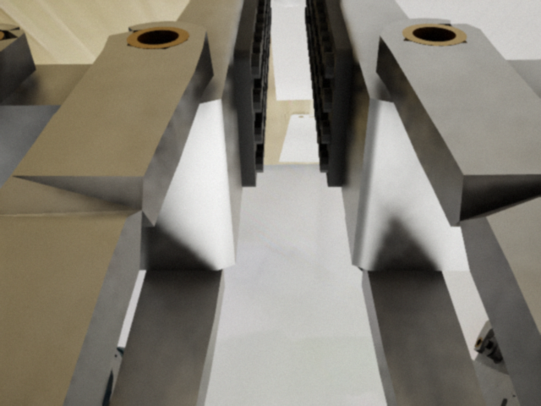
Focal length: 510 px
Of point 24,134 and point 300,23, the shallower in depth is point 24,134.
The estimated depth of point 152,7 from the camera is 269 mm.
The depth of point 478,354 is 274 mm.
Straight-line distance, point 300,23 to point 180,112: 140 mm.
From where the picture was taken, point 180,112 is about 40 mm away.
